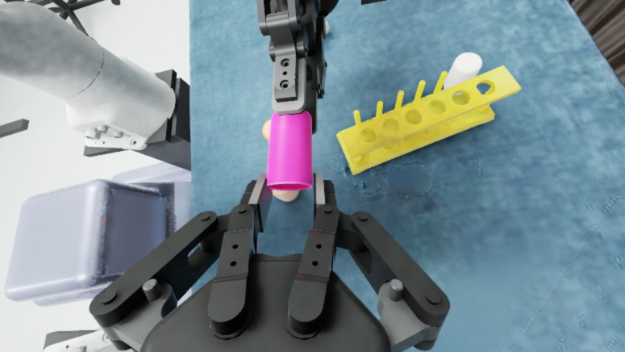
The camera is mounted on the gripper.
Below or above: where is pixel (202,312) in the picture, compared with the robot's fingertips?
Below
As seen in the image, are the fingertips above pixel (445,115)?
No
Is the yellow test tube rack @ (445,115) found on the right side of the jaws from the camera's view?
Yes
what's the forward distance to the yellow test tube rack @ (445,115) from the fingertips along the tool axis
6.5 in
